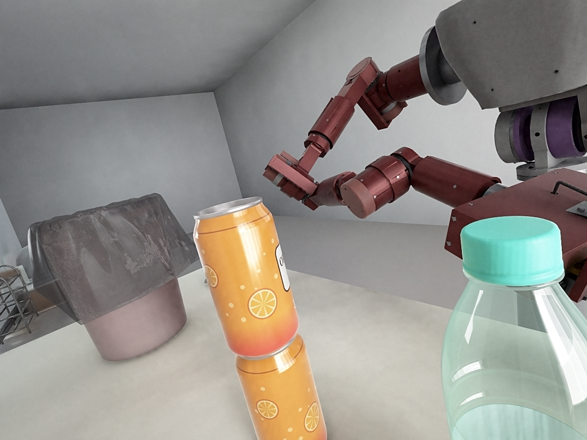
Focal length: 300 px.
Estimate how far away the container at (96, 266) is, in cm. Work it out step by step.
Physical size ≈ 15.7 cm
Opposite edges: (88, 209), (131, 302)
Size in the image = √((131 − 88)² + (302 − 209)²) = 102 px
Depth = focal length × physical size / size in the image = 300 × 15.7 / 102 = 46.2 cm
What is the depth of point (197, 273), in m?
0.89
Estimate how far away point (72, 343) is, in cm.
62.4
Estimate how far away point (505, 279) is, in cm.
11.1
